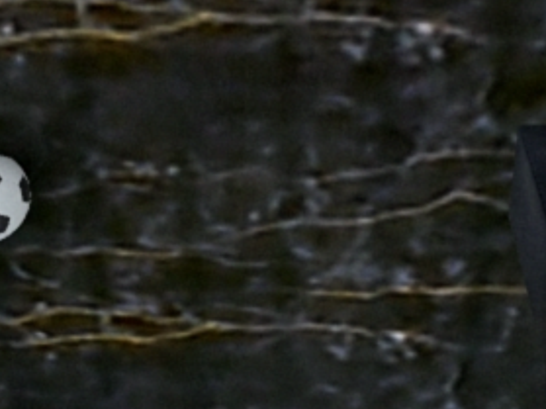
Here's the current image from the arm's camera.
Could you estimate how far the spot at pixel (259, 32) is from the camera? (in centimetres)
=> about 42.6 cm
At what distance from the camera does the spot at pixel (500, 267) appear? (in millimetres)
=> about 483 mm
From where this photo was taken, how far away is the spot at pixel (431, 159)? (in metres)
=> about 0.455 m
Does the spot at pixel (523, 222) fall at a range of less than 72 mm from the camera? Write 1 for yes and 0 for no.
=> 0
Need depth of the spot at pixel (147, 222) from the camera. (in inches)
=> about 18.7 in
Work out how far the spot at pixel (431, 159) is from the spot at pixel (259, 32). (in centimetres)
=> about 8.7 cm
